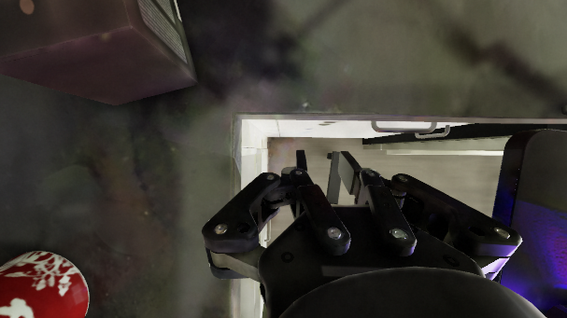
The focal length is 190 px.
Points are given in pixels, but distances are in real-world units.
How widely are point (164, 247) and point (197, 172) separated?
8.3 cm

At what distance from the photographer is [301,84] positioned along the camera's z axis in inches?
7.33

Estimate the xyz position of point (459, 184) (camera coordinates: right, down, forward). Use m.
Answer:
(0.981, 0.142, 1.063)

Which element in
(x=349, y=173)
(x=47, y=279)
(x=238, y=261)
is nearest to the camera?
(x=238, y=261)

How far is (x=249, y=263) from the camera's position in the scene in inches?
3.05

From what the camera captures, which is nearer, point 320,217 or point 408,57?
point 320,217

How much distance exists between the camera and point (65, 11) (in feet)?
0.325

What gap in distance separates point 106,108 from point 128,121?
0.94 inches

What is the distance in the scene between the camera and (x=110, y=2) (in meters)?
0.099

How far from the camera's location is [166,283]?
0.640 ft

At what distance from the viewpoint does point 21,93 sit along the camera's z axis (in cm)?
18.6

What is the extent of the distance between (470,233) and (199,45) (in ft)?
0.770

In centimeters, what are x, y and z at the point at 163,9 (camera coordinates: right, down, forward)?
(-8.9, -11.1, 14.6)

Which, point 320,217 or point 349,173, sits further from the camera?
point 349,173

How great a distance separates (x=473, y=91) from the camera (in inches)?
7.37

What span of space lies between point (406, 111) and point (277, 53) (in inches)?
5.40

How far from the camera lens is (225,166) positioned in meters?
0.190
